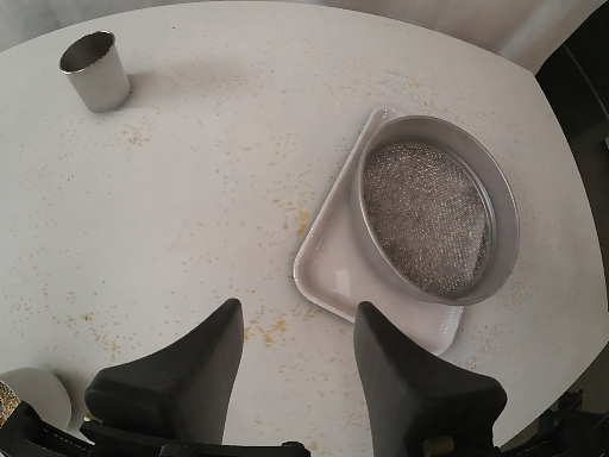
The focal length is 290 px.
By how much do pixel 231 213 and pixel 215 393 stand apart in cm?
21.1

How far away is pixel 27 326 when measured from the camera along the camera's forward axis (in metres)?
0.192

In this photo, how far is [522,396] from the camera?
0.280 meters

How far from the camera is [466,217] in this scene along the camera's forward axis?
31.2cm

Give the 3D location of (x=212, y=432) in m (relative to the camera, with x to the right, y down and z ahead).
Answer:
(-0.027, 0.060, 0.067)

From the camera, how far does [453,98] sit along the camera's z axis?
39.2cm

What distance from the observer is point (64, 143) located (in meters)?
0.251

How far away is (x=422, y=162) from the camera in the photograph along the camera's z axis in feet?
1.092

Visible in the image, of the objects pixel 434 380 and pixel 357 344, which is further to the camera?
pixel 357 344

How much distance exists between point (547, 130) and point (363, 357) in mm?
689

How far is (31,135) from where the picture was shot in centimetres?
24.2

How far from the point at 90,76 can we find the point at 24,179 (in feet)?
0.505

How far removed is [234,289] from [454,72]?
50.3 centimetres

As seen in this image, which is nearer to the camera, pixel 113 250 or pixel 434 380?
pixel 434 380

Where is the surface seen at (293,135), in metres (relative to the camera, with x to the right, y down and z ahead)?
(-0.013, -0.104, 0.309)

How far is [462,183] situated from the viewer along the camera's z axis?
0.339 metres

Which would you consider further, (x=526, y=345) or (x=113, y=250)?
(x=526, y=345)
